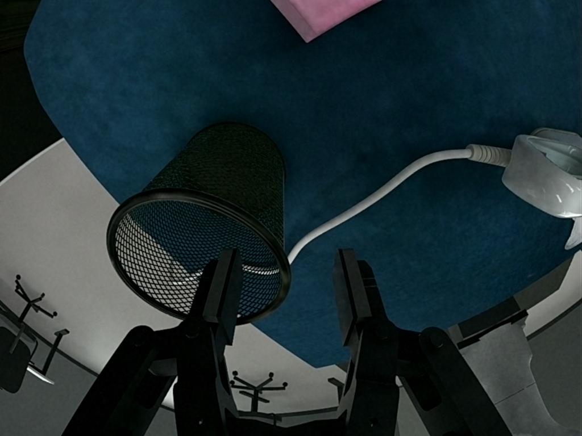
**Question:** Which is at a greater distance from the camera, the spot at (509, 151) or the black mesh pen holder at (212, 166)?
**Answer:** spot at (509, 151)

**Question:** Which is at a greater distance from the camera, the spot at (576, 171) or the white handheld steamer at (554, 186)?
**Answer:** spot at (576, 171)

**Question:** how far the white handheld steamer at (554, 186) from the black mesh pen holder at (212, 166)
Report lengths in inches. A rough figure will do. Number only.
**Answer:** 7

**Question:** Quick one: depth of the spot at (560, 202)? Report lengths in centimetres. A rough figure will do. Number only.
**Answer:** 9

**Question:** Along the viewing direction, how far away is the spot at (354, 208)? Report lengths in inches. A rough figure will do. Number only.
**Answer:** 7

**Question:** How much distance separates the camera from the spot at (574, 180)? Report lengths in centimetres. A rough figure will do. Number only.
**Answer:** 8

